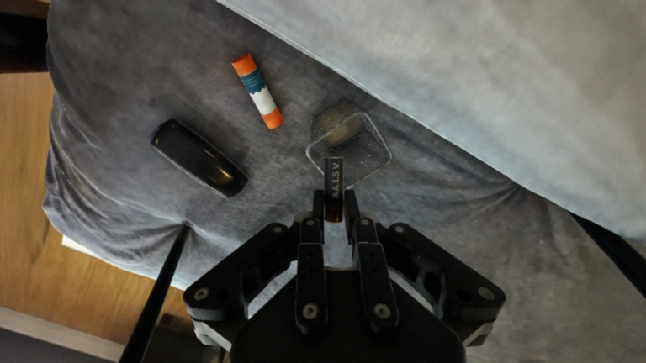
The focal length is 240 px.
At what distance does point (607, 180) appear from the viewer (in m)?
0.24

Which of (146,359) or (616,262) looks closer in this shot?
(616,262)

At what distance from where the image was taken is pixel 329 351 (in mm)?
81

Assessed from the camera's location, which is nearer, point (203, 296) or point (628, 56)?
point (203, 296)

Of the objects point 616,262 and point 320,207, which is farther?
point 616,262

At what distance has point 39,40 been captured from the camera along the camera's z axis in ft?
1.32

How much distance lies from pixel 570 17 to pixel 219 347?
71.49 inches

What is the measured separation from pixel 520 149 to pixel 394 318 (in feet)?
0.82

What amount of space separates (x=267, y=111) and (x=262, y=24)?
0.14 metres

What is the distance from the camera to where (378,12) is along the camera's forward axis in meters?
0.18

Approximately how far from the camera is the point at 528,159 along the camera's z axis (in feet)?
0.82

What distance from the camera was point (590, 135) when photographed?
0.22 m

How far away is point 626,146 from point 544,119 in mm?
81

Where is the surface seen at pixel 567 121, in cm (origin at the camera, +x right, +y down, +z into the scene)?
(21.4, -5.3, 21.1)

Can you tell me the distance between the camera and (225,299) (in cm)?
10.2

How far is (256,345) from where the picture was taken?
0.08 m

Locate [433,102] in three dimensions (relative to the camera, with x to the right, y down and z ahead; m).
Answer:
(0.106, -0.076, 0.232)

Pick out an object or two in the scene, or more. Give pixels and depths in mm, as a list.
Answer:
- mesh stationery holder (339, 132): 422 mm
- small battery (330, 169): 170 mm
- glue stick (267, 104): 354 mm
- black glasses case (232, 181): 419 mm
